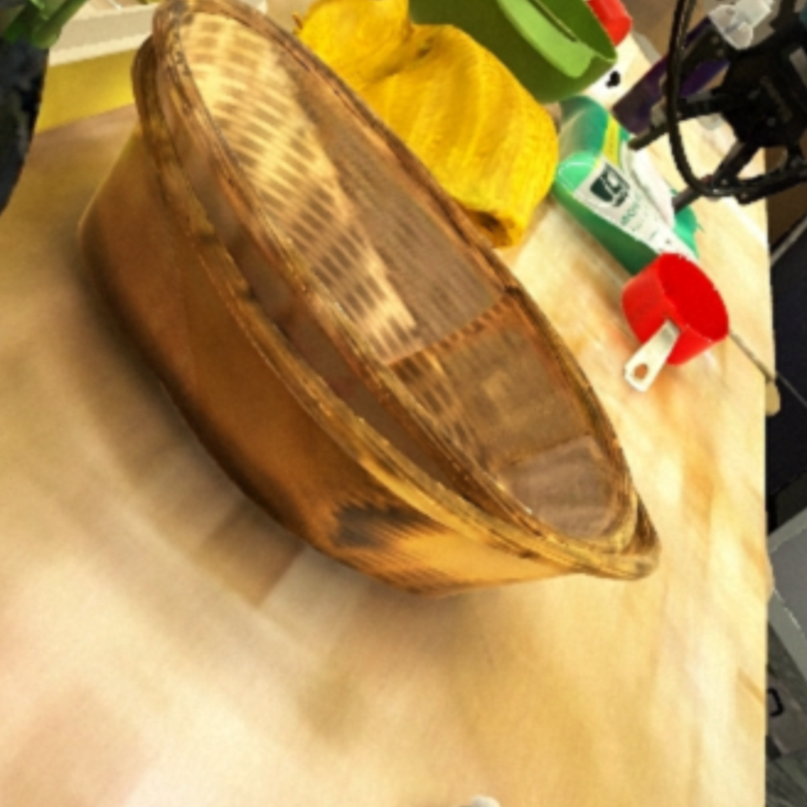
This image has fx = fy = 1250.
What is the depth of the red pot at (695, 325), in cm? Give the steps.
Actual size: about 6.8 cm
Opposite edges: (635, 277), (689, 361)
Size in pixels = sqrt((689 - 635)^2 + (361 - 277)^2) = 100 px
Distance from the camera = focal length * actual size / size in pixels = 1250 * 6.8 / 100 = 85.0 cm
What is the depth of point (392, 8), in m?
0.702
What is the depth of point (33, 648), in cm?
30.1
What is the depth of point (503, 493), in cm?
36.6
